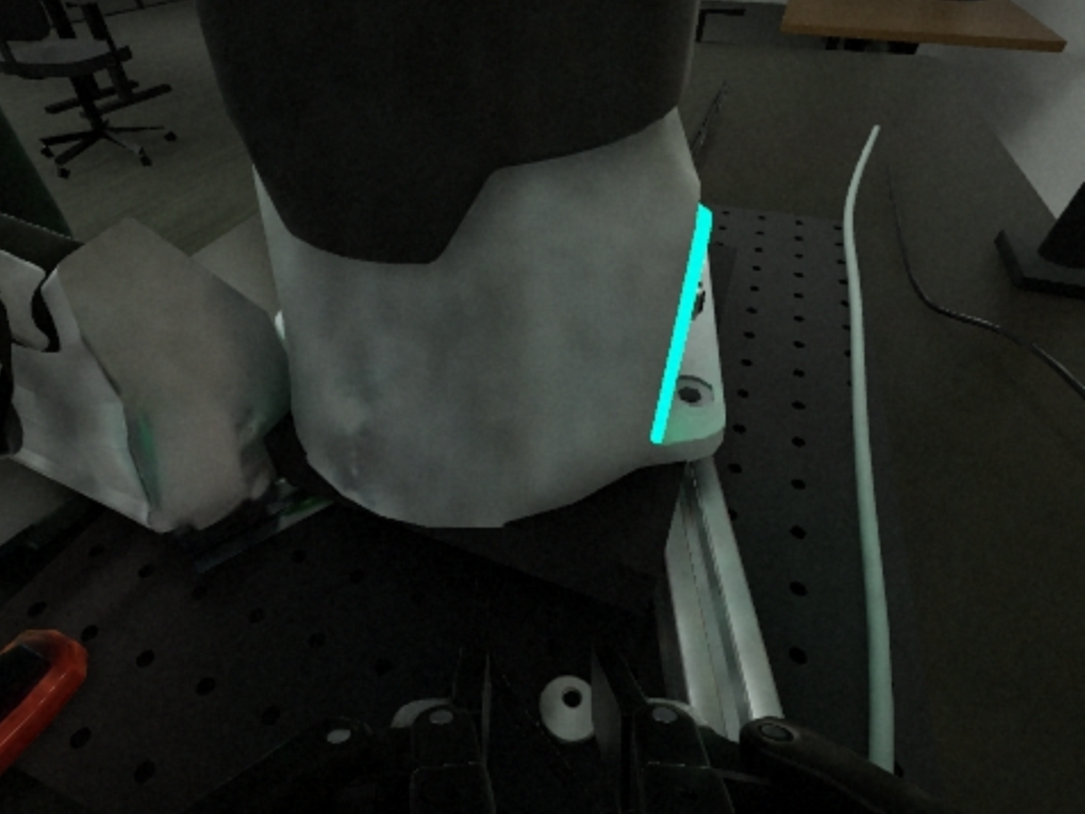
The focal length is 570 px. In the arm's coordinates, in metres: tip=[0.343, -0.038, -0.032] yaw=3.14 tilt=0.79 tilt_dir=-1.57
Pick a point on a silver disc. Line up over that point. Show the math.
Silver disc: at (578, 719)
Spot straight below the gripper: (533, 731)
Error right in the image ≈ 0.013 m
Error up in the image ≈ -0.002 m
Image right, in the arm's axes = (cos(yaw), sin(yaw)) = (cos(3.14), sin(3.14)) = (-1.000, 0.002)
Image up, in the arm's axes = (-sin(yaw), cos(yaw)) = (-0.002, -1.000)
Move = error right × image right + error up × image up = 0.013 × (-1.000, 0.002) + (-0.002) × (-0.002, -1.000) = (-0.013, 0.002) m
Goal = tip + move = (0.343, -0.038) + (-0.013, 0.002) = (0.330, -0.036) m
Distance to move = √((-0.013)² + 0.002²) = 0.013 m
Lined up already (within 0.02 m)? 0.013 < 0.02, so yes
